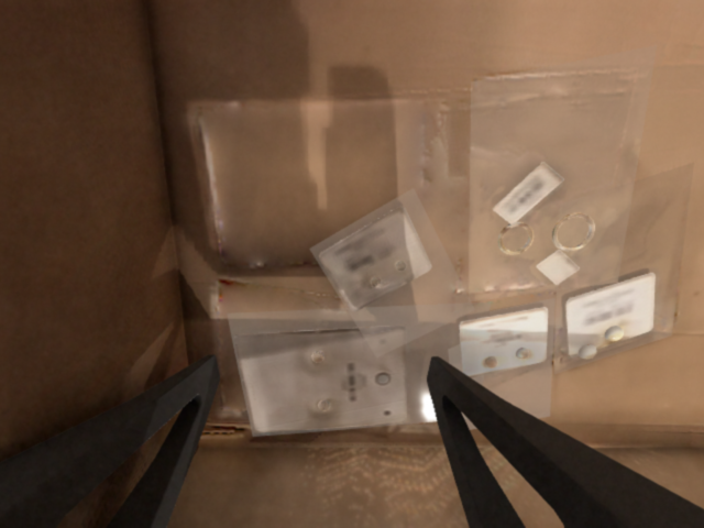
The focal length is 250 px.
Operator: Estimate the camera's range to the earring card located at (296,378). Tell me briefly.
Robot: Looks like 11.6 centimetres.
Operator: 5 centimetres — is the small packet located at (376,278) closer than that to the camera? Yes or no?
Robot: No
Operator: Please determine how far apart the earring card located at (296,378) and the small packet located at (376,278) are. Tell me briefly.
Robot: I get 6.2 centimetres.
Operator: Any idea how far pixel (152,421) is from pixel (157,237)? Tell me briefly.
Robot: My estimate is 6.1 centimetres.
